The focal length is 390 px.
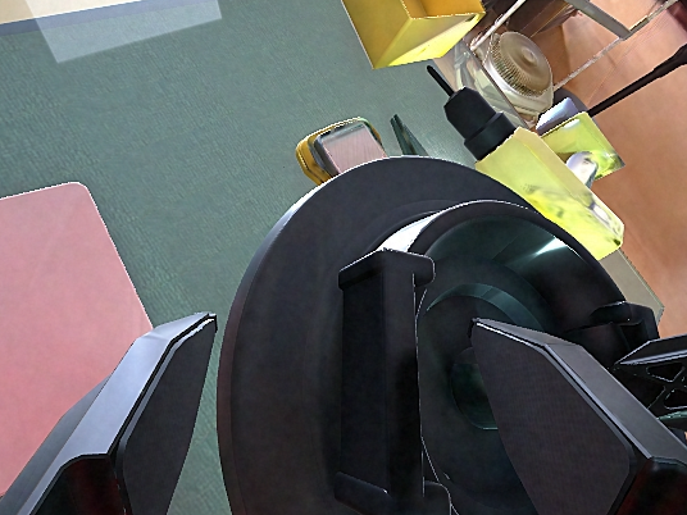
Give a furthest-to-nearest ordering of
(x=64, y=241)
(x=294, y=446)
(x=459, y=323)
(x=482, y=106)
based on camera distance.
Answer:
(x=482, y=106)
(x=64, y=241)
(x=459, y=323)
(x=294, y=446)

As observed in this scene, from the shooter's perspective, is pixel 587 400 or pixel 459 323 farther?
pixel 459 323

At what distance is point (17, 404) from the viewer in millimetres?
176

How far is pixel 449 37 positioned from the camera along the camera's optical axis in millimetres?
395

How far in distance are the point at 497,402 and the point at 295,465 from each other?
0.052m

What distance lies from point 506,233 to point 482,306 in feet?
0.097

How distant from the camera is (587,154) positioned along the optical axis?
47.8cm

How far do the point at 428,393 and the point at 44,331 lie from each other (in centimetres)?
19.6

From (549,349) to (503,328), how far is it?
17 millimetres

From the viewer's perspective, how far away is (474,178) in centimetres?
17.1

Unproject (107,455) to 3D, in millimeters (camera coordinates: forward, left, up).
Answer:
(48, 32, -26)

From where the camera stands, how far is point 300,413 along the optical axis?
0.339ft

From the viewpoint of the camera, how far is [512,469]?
13.8 cm

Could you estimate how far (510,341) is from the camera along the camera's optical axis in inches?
3.45

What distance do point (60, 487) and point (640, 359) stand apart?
0.163 m

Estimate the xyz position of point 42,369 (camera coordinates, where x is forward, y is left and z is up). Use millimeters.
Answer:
(185, 156, -58)

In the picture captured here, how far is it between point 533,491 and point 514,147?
345mm

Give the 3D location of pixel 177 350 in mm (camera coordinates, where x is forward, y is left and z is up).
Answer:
(71, 32, -18)

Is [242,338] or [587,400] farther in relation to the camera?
[242,338]

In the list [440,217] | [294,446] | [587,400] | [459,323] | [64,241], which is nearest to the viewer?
[587,400]

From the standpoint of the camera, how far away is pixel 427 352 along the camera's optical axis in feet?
0.443

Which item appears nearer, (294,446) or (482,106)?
(294,446)

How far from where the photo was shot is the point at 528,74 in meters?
1.594
